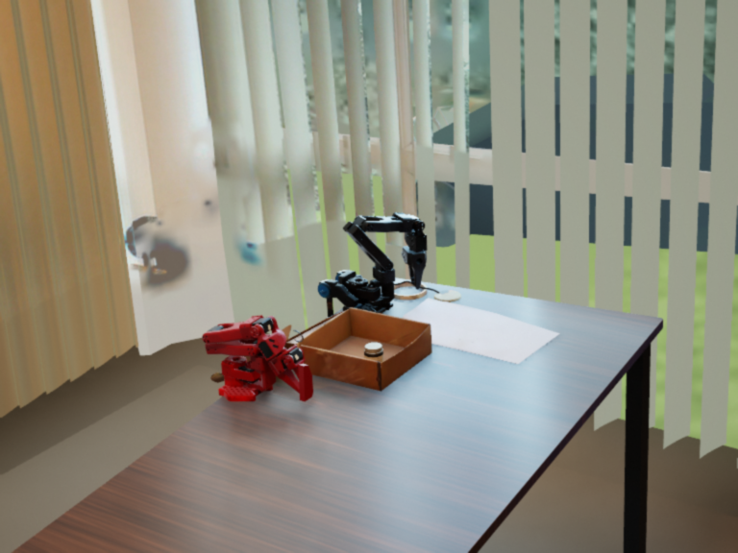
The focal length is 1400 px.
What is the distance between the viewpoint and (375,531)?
2424 mm

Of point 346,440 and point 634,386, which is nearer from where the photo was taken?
point 346,440

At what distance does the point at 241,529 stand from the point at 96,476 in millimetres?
1828

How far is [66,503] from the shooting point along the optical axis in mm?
4040

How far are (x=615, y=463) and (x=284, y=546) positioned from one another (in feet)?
6.238

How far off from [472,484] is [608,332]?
2.378 ft

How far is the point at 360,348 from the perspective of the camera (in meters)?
3.125

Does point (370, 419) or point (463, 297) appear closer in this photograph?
point (370, 419)

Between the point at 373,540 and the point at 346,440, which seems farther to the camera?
the point at 346,440

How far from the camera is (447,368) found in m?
3.011

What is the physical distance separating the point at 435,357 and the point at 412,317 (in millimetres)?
227

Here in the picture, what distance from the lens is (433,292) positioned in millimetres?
3409

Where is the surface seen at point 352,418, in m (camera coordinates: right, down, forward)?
(-0.034, 0.285, 2.820)

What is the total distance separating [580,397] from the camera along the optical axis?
2.849 metres

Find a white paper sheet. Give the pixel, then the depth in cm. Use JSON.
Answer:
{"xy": [485, 337], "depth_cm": 314.3}

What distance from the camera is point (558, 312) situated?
10.682ft

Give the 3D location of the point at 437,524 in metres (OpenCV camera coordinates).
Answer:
(0.119, 0.431, 2.433)

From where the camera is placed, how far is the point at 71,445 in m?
4.365
